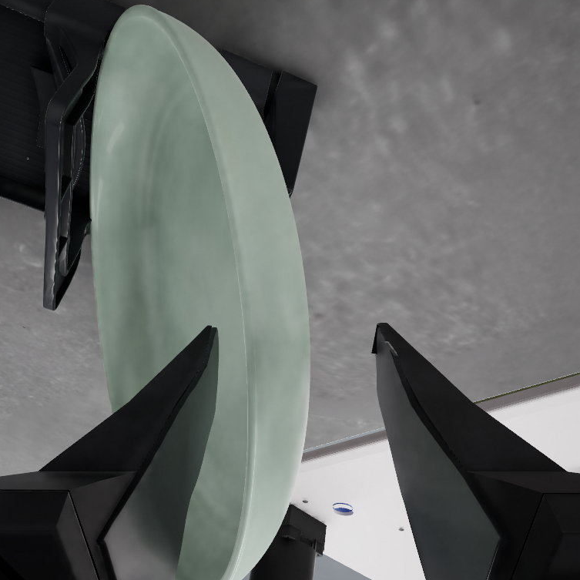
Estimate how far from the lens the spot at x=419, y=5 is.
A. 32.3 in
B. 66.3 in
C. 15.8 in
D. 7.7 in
D
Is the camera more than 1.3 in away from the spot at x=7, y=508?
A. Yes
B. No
A
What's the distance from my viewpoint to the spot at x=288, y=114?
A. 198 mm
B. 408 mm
A
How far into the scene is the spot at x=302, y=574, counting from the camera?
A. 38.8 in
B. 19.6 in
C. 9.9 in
B
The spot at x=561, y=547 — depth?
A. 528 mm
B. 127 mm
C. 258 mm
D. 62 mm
D
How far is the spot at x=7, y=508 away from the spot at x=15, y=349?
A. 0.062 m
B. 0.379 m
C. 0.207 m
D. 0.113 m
B
